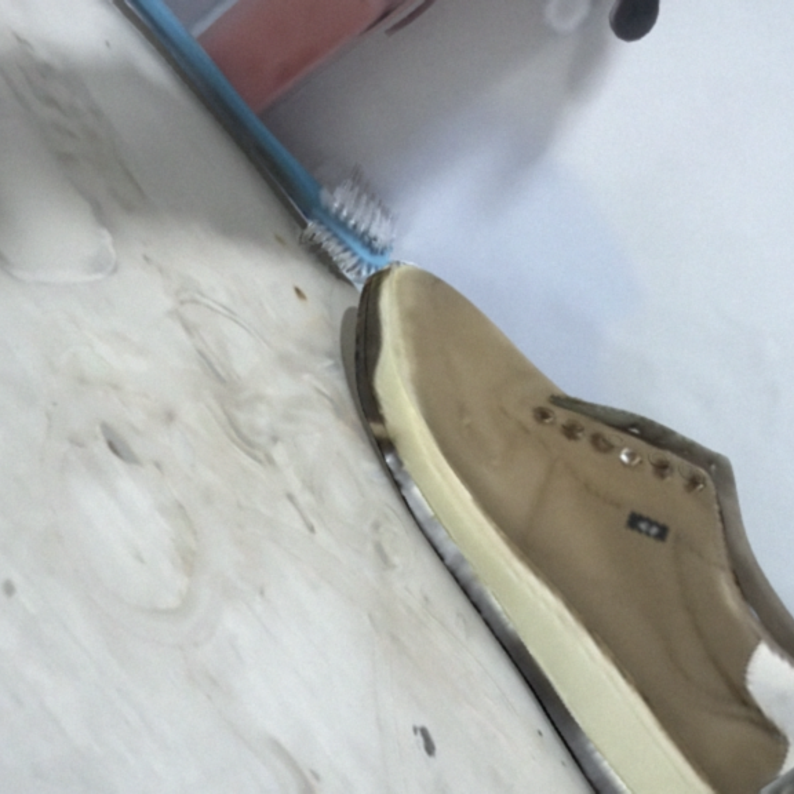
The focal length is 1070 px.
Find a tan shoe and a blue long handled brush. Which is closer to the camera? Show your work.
Tan shoe: pixel (520, 490), depth ≈ 44.6 cm
Blue long handled brush: pixel (359, 239), depth ≈ 55.1 cm
Compare the depths: 44.6 < 55.1
Answer: tan shoe
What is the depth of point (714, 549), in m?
0.44
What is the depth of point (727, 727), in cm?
43.4
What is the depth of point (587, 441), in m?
0.46
